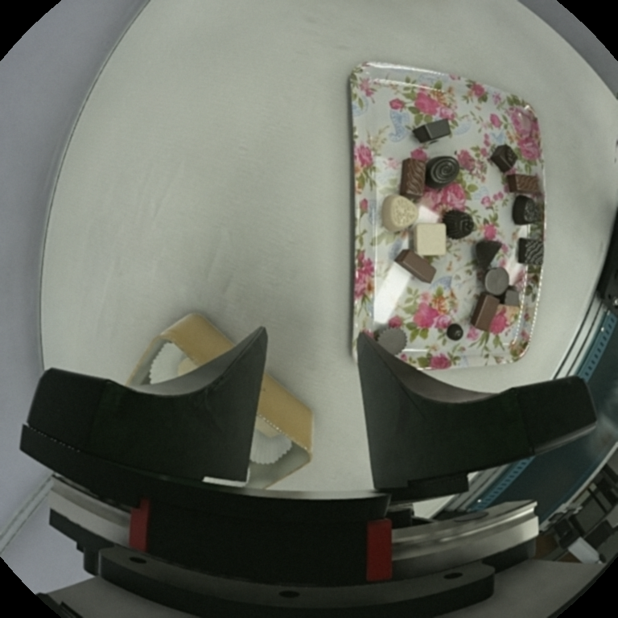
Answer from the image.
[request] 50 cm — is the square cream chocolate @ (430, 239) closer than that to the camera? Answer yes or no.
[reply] Yes.
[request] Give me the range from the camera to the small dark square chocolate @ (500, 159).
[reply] Approx. 18.6 cm.
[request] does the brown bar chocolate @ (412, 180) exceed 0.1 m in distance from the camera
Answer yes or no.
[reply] Yes.
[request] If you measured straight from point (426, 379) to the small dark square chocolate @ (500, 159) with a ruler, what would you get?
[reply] Approx. 24.3 cm.
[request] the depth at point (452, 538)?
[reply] Approx. 2.4 cm.
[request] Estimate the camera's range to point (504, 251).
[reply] Approx. 22.2 cm.
